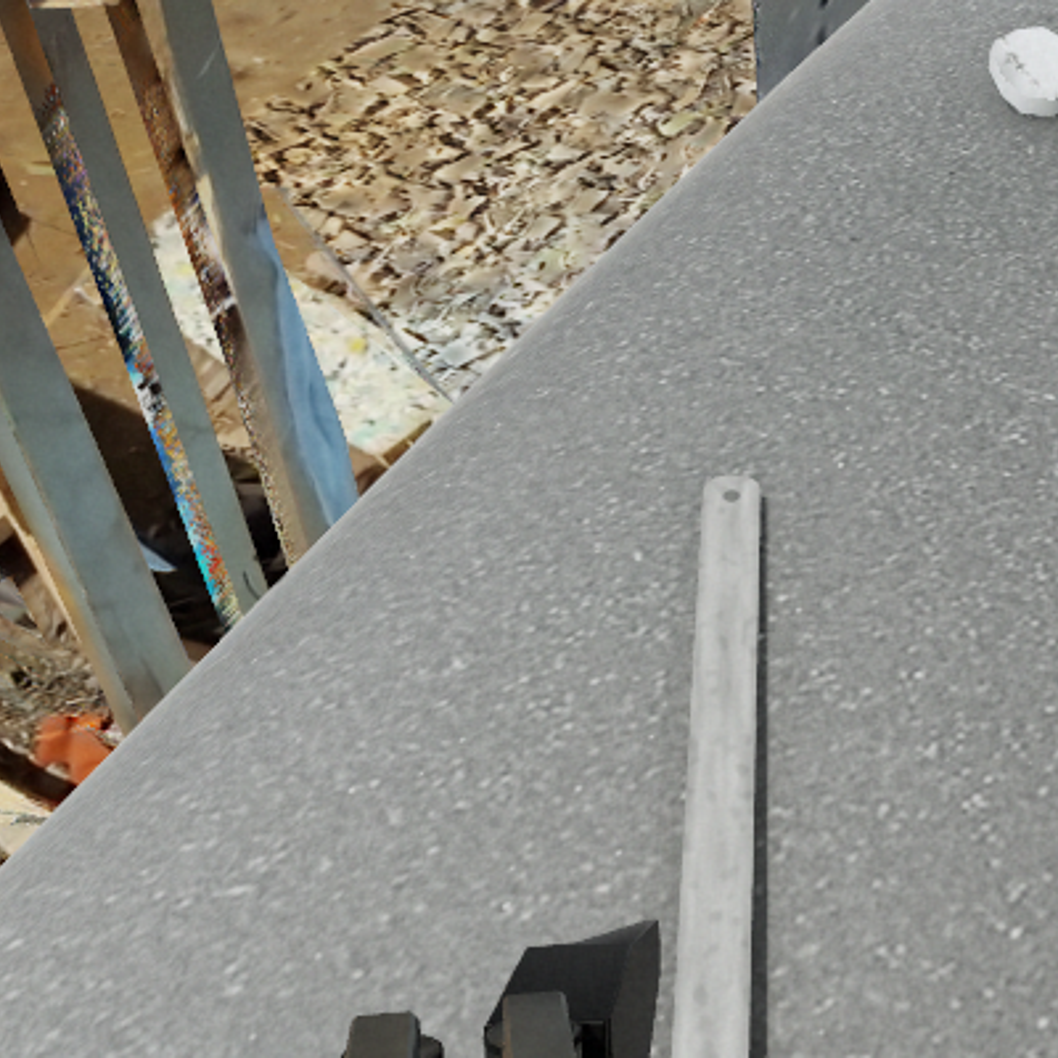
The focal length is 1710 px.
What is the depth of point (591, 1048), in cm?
16.9
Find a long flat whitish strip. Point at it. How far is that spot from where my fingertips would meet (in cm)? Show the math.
Where the fingertips would meet: at (871, 923), depth ~ 22.9 cm
Long flat whitish strip: at (731, 659), depth ~ 36.1 cm
Forward = object depth - fingertip depth = 36.1 - 22.9 = 13.2 cm
Right of the fingertips ~ -1.7 cm
Down from the fingertips ~ -2.5 cm
Distance = sqrt(forward**2 + right**2 + down**2) = sqrt(13.2**2 + (-1.7)**2 + (-2.5)**2) = 13.5 cm
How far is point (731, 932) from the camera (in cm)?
31.4
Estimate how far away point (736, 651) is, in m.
0.363
